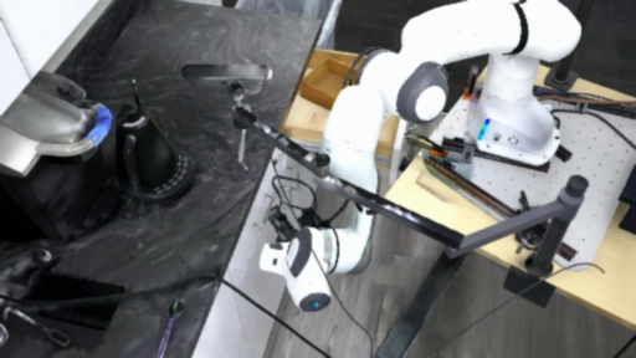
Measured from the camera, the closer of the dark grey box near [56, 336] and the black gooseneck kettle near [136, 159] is the dark grey box.
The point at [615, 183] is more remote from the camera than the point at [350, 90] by 0.9ft.
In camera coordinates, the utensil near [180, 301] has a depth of 4.1ft.
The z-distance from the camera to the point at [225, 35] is 6.2ft.
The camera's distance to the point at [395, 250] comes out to 7.8ft.
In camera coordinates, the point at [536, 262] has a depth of 4.2ft.
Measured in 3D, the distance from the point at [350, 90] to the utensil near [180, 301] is 1.9ft.
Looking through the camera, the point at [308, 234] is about 4.1ft away.
